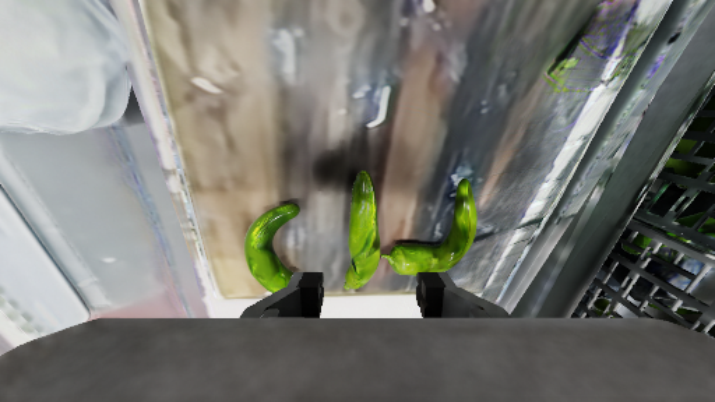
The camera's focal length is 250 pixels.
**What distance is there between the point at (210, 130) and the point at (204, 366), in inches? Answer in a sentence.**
The direct distance between the point at (210, 130) and the point at (204, 366) works out to 8.6 inches.

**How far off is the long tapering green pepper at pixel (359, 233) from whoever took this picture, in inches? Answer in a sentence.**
The camera sees the long tapering green pepper at pixel (359, 233) at a depth of 10.3 inches.

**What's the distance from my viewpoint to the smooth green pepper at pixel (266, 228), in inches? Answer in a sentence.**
The estimated depth of the smooth green pepper at pixel (266, 228) from the camera is 10.0 inches.

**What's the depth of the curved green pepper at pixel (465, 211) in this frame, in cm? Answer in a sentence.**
The camera is separated from the curved green pepper at pixel (465, 211) by 28.2 centimeters.

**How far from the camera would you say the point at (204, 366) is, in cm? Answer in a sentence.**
From the viewpoint of this photo, the point at (204, 366) is 6.1 centimeters away.

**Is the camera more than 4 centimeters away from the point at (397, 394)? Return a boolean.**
true

